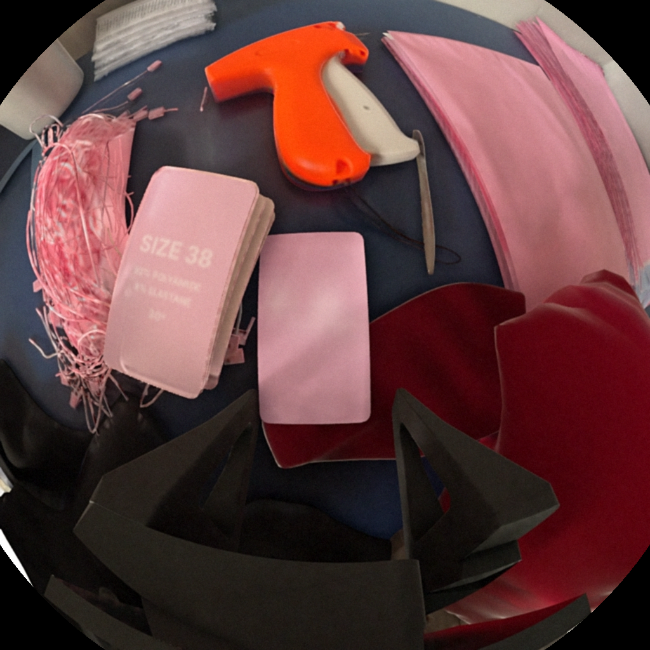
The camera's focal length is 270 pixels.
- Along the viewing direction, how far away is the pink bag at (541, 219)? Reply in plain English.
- 12.9 cm.
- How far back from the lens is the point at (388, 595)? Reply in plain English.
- About 2.7 cm.
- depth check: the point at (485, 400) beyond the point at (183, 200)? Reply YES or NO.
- YES
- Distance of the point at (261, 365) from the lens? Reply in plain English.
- Approximately 11.4 cm.
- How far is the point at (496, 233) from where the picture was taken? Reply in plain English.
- I'd estimate 13.1 cm.
